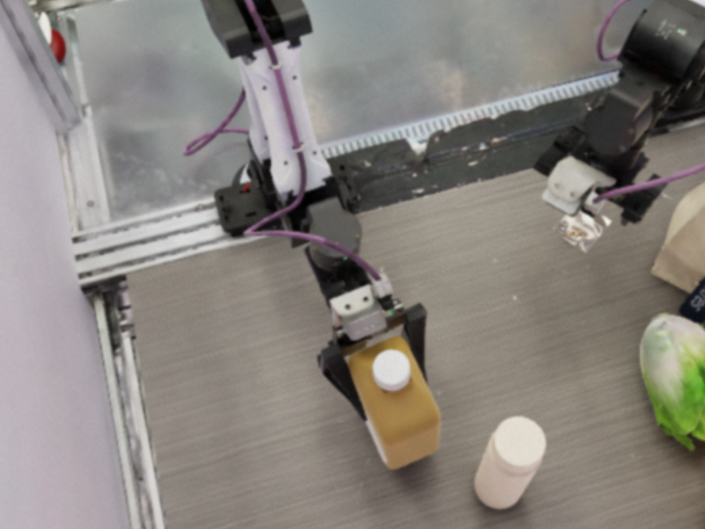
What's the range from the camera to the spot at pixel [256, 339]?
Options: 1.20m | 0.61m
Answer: 1.20m
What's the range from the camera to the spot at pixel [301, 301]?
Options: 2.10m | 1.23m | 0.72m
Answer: 1.23m
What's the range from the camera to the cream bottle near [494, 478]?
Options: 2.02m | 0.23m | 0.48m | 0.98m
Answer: 0.98m
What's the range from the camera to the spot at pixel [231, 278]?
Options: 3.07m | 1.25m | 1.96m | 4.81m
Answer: 1.25m
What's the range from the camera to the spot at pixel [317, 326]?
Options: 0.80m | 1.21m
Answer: 1.21m
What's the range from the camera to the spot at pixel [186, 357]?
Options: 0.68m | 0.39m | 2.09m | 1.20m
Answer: 1.20m
